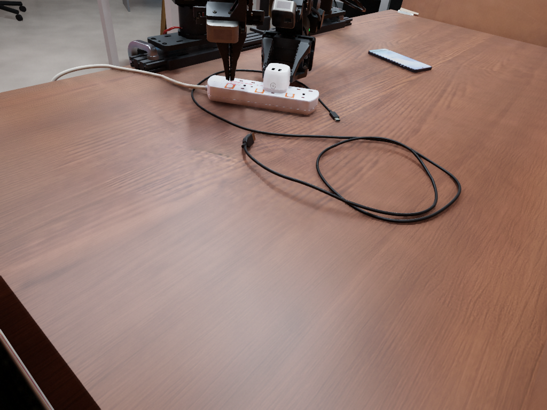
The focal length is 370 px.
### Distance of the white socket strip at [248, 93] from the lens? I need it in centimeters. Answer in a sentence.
The white socket strip at [248, 93] lies at roughly 63.4 centimetres from the camera.

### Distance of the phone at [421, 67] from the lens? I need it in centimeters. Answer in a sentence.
The phone at [421, 67] lies at roughly 90.2 centimetres from the camera.

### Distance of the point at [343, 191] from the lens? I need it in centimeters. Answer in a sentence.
The point at [343, 191] lies at roughly 47.9 centimetres from the camera.

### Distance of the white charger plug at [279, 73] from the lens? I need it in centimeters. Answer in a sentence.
The white charger plug at [279, 73] lies at roughly 62.8 centimetres from the camera.

